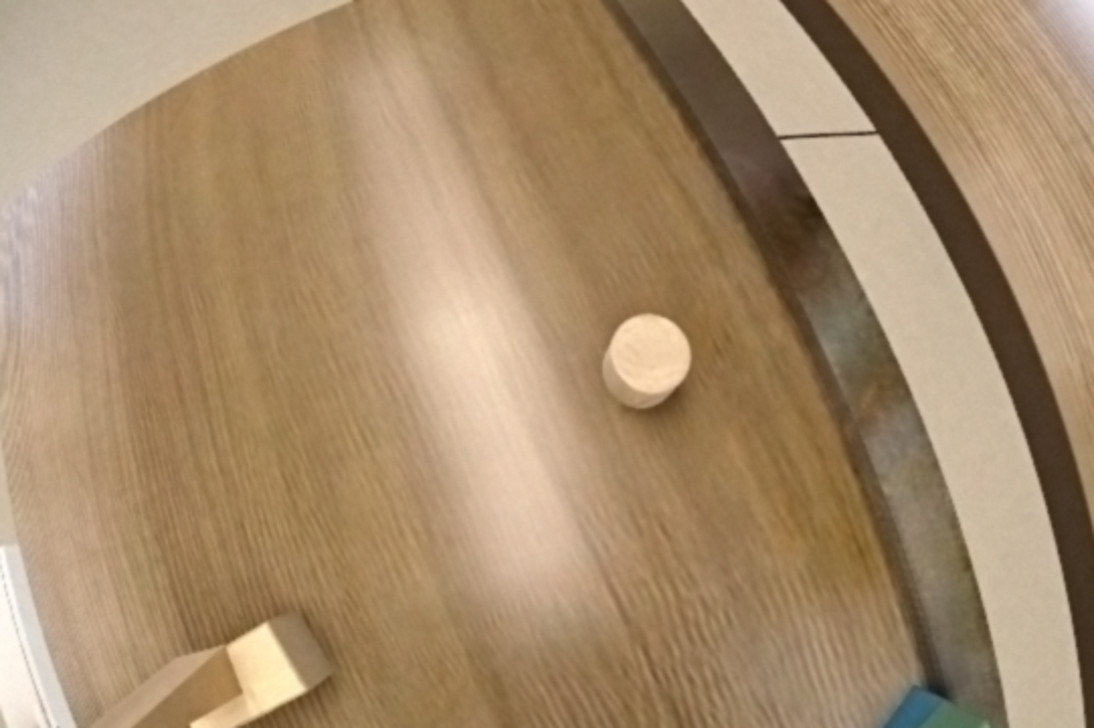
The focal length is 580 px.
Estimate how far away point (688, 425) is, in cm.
23.1
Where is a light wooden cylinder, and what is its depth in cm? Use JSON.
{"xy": [631, 354], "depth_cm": 20.4}
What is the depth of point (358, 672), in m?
0.213
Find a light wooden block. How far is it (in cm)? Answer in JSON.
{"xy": [263, 662], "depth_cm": 18.4}
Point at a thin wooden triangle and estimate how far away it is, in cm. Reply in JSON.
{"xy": [130, 724], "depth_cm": 11.9}
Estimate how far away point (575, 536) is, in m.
0.224
